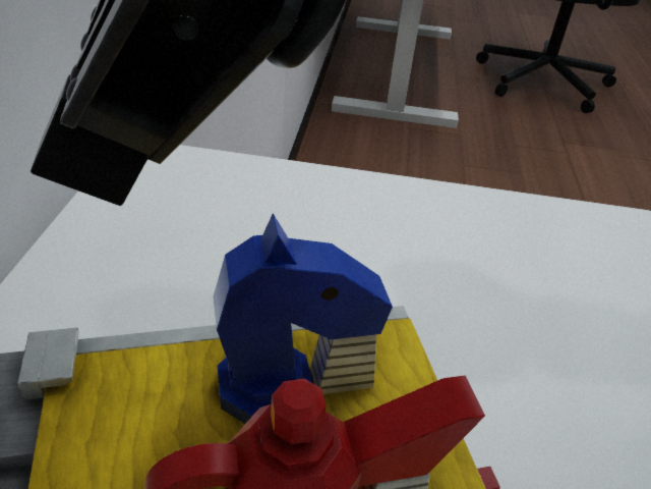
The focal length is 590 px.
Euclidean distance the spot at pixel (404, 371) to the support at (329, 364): 3.4 centimetres
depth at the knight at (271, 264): 15.7 centimetres
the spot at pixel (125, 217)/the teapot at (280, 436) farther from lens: The spot at pixel (125, 217)
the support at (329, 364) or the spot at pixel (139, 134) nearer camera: The spot at pixel (139, 134)
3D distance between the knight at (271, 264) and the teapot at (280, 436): 4.7 centimetres
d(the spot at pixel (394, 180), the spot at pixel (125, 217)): 27.3 centimetres
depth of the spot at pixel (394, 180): 63.0 centimetres
